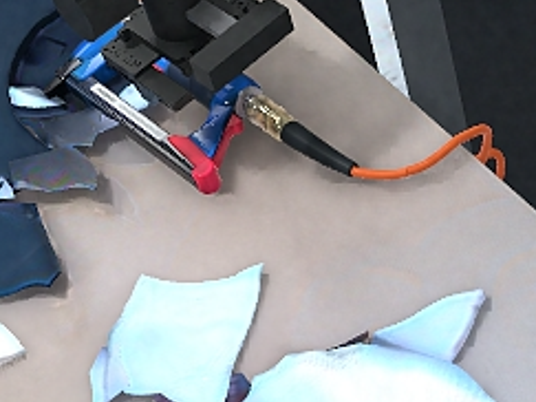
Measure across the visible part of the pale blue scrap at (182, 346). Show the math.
Physical size ≈ 11.0 cm
Endpoints: (108, 340), (237, 352)
Size in pixels = √((237 − 108)² + (352 − 340)²) = 130 px
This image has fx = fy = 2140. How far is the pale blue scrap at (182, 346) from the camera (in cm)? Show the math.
Depth = focal length × physical size / size in pixels = 2140 × 11.0 / 130 = 181.1 cm
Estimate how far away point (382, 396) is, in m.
1.672
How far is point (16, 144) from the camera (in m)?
1.917
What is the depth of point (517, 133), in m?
2.155
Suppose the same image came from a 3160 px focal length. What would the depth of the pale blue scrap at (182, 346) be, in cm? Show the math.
Depth = focal length × physical size / size in pixels = 3160 × 11.0 / 130 = 267.4 cm
